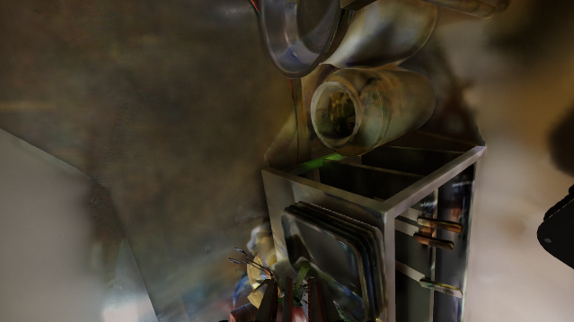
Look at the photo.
the metal tray near column 359, row 242 lateral offset from jaws: Right 13.4 centimetres
the spot at pixel column 349, row 286 L-R distance from jaws: Right 13.9 centimetres
the metal tray near column 359, row 242 forward separation from fingertips along the gripper's axis: 27.3 centimetres
fingertip plane to the spot at pixel column 355, row 282: 35.3 centimetres
gripper advance to level with the spot at pixel column 349, row 286: 37.6 centimetres
the spot at pixel column 391, row 249 from gripper fingertips: 44.5 centimetres
the spot at pixel column 355, row 282 left/right of gripper: Right
